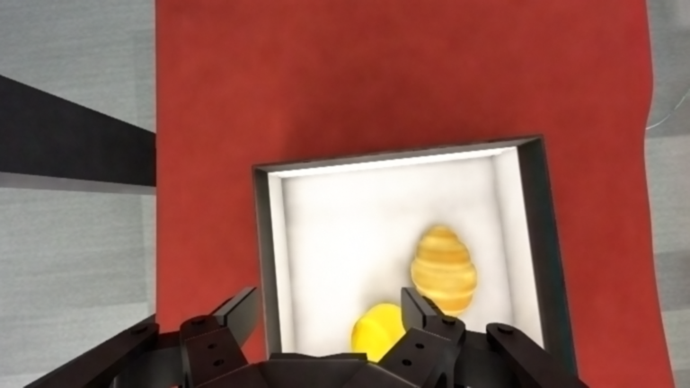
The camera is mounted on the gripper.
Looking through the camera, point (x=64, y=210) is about 1031 millimeters away.
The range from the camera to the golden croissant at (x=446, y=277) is 215 millimeters.
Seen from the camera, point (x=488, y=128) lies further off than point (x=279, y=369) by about 202 millimeters.
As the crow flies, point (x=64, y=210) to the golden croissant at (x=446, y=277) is 1594 millimeters.
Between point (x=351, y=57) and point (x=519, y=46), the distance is 201 millimeters.
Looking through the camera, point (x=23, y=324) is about 1007 millimeters away.
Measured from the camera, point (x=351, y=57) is 273 millimeters away.
